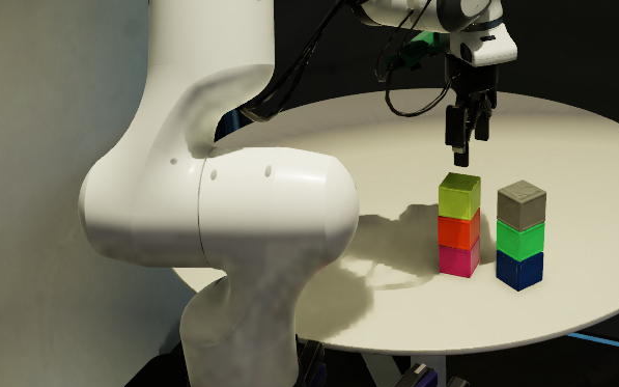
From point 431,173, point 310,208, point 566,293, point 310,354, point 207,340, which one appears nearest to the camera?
point 310,208

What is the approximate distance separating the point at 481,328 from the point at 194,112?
27.96 inches

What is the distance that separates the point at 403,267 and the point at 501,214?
0.651 feet

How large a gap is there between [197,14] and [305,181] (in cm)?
16.5

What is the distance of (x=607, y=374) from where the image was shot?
2.272m

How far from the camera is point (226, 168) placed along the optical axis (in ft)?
2.529

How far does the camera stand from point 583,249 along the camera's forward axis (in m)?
1.485

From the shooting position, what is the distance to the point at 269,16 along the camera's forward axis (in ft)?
2.564

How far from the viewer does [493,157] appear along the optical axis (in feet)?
5.935

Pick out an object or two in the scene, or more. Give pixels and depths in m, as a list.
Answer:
- yellow green block (463, 195): 1.372 m
- grey block (517, 214): 1.337 m
- orange block (458, 228): 1.401 m
- pink block (460, 260): 1.429 m
- dark blue block (513, 276): 1.391 m

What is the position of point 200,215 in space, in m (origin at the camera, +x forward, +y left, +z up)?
(0.762, 0.092, -0.018)

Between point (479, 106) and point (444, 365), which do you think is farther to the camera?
point (444, 365)

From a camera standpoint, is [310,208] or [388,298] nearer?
[310,208]

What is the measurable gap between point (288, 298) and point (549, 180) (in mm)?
1021

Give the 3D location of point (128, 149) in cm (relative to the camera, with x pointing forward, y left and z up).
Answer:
(78.2, 15.8, 3.8)

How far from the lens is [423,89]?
84.73 inches

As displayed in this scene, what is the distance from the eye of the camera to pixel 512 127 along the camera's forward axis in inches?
75.84

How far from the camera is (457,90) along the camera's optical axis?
128.5 centimetres
